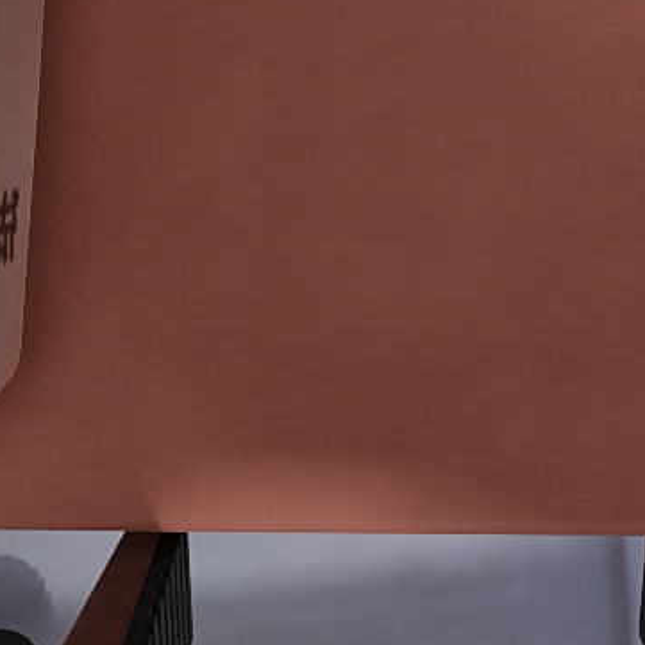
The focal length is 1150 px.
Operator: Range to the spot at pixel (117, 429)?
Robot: Looks like 15.4 cm.
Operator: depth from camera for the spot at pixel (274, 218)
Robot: About 14.8 cm from the camera.
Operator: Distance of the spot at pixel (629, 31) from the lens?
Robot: Looks like 14.1 cm.
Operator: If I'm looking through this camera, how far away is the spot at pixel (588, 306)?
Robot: The depth is 14.7 cm.
